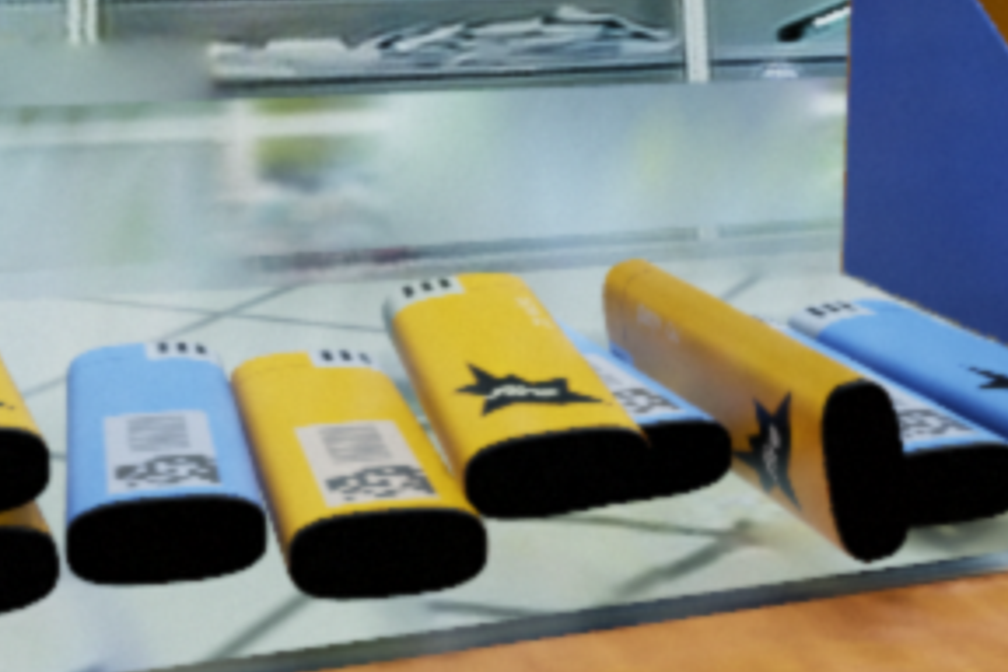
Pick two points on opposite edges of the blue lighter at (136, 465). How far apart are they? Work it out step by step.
Actual size ≈ 2.5 cm
Edge pixels: (67, 465), (251, 465)
Size in pixels = 251 − 67 = 184 px
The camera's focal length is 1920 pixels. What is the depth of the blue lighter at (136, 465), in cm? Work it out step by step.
Distance = focal length × actual size / size in pixels = 1920 × 2.5 / 184 = 26.1 cm
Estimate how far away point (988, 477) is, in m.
0.265
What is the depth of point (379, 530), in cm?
23.4
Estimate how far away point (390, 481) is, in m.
0.246
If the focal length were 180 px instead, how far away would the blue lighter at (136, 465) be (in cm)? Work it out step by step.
Distance = focal length × actual size / size in pixels = 180 × 2.5 / 184 = 2.4 cm
